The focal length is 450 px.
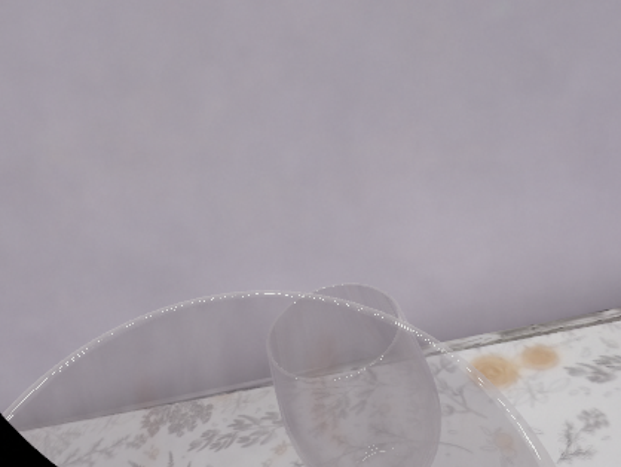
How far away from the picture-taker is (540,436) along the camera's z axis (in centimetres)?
33.7

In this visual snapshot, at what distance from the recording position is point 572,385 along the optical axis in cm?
36.5

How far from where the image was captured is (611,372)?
1.200 feet

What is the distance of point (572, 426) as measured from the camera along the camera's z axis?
33.7 centimetres

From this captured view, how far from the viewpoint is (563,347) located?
15.65 inches

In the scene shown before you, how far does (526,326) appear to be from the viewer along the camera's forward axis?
445 millimetres

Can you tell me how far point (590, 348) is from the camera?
389 millimetres

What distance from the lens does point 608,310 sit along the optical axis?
0.435 meters

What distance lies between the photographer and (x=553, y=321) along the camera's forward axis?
0.441 metres
